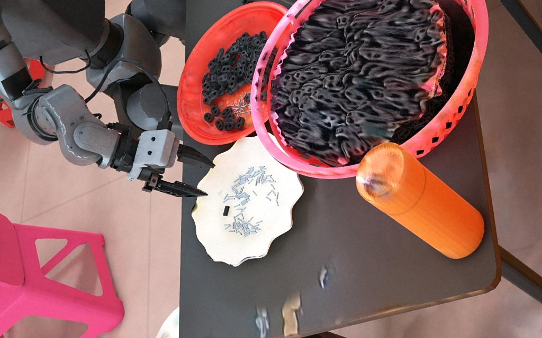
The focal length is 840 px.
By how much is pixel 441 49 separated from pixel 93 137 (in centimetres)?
46.5

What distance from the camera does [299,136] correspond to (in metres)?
1.077

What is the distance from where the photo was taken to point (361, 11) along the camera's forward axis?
111.1cm

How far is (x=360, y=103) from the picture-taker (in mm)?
1044

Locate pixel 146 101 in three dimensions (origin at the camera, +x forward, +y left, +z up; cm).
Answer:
(147.5, 21.8, 11.9)

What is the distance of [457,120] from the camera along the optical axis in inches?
39.83

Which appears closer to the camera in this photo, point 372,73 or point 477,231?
point 477,231

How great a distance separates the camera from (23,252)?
2.247 metres

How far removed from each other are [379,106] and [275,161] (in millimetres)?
216

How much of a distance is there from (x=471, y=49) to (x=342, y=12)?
0.669ft

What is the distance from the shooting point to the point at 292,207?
3.670 ft

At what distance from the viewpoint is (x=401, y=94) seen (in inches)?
39.90

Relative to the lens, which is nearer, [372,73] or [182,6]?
[372,73]

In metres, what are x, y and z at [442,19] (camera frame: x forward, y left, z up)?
(1.024, -0.209, 0.183)

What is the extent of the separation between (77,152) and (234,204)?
9.33 inches

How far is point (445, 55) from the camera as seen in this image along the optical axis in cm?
100.0

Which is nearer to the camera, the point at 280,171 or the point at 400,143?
the point at 400,143
